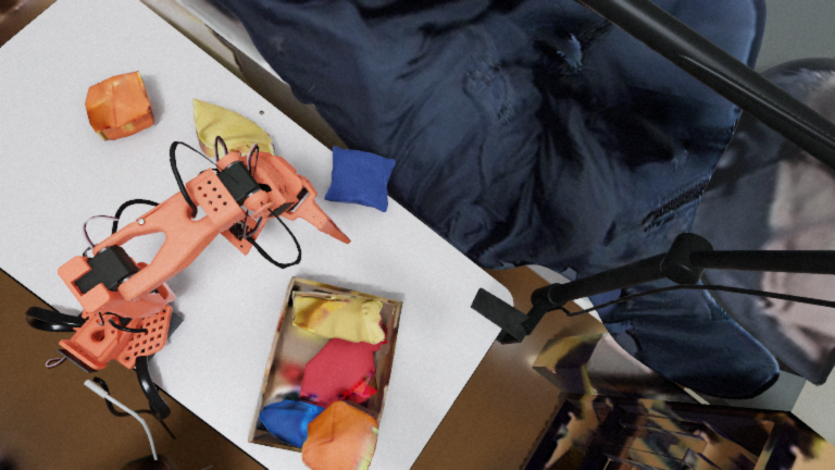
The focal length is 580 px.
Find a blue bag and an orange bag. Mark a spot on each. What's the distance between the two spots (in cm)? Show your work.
Blue bag: at (359, 186), depth: about 83.8 cm
Orange bag: at (343, 440), depth: about 67.7 cm
Gap in the image plane: about 30.8 cm
Depth gap = 83.8 - 67.7 = 16.1 cm
Distance = sqrt(gap in the image plane^2 + depth gap^2) = sqrt(30.8^2 + 16.1^2) = 34.8 cm
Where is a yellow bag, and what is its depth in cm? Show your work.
Position in the image: (321, 306)
Edge pixels: (293, 312), (381, 322)
Size in pixels = sqrt((381 - 293)^2 + (322 - 312)^2) = 89 px
Actual size: about 11.6 cm
Depth = focal length * actual size / size in pixels = 580 * 11.6 / 89 = 75.6 cm
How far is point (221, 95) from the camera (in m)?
0.849
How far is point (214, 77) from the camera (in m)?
0.852
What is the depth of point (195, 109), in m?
0.771
